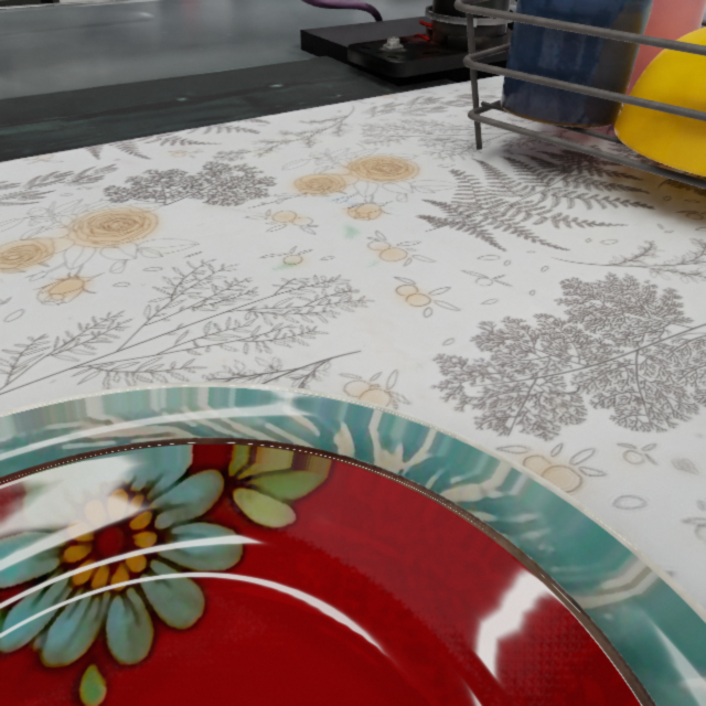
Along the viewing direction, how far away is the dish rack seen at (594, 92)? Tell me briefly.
I'd say 29.8 cm.

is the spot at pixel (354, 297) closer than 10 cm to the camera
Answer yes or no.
No

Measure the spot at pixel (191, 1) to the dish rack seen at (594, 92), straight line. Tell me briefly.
Roughly 64.7 cm in a straight line.

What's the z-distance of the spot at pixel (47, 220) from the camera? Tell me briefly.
Estimated at 29.9 cm.

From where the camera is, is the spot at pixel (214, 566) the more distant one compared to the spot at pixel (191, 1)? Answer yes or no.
No

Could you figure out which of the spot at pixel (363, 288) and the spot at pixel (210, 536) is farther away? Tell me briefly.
The more distant is the spot at pixel (363, 288).

